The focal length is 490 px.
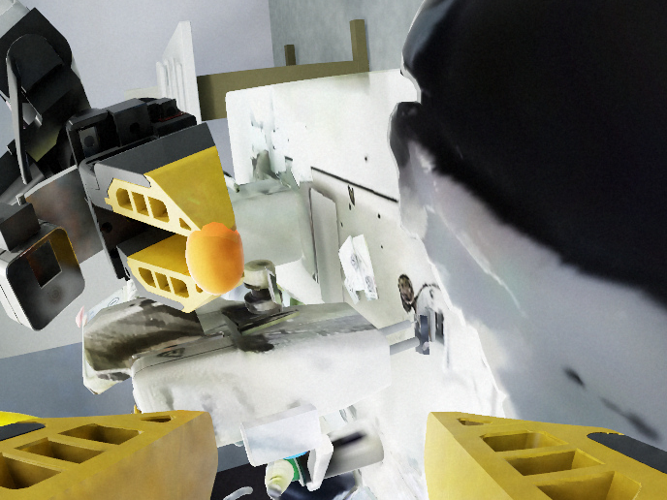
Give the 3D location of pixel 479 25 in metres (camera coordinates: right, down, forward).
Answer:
(0.079, -0.122, 0.239)

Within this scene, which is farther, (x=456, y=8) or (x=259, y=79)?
(x=259, y=79)

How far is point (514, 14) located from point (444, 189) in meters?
0.12

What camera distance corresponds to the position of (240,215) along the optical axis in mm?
653

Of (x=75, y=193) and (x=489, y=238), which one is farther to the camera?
(x=489, y=238)

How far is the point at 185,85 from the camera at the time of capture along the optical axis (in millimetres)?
1696

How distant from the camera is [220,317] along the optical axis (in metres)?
0.35

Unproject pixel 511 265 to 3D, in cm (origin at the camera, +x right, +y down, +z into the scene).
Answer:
(9.6, 0.9, 25.3)

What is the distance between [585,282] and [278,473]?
0.25 metres

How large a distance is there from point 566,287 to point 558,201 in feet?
0.14

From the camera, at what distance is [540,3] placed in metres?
0.20

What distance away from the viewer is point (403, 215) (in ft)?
1.16

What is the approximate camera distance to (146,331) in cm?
30.2

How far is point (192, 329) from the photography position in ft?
1.03

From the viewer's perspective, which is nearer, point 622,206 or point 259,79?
point 622,206

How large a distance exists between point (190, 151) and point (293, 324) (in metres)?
0.18

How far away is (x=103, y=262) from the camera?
169.4 centimetres

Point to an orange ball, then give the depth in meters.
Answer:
[213, 271], 0.190 meters
